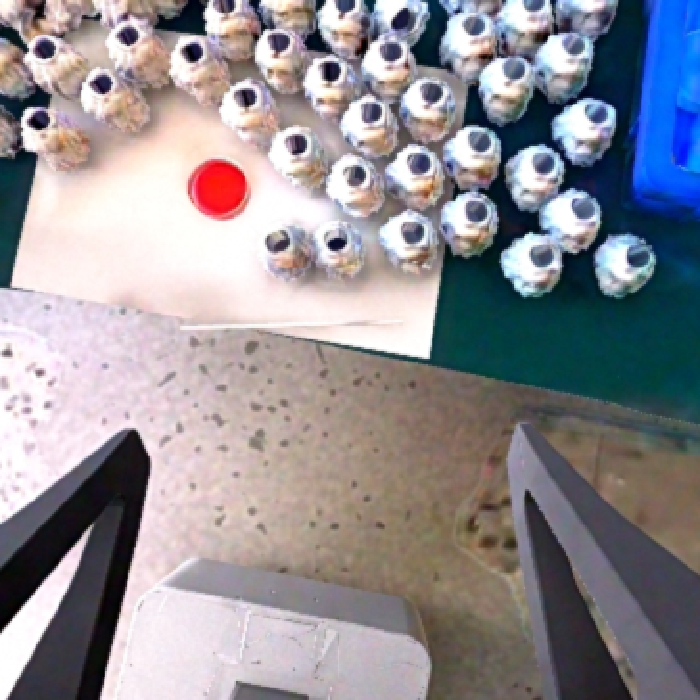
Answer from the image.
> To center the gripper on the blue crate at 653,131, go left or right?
Right
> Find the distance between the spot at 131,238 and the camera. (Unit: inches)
15.6 inches
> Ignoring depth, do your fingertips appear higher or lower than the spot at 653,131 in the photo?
Lower
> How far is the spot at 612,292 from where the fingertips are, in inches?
12.2 inches
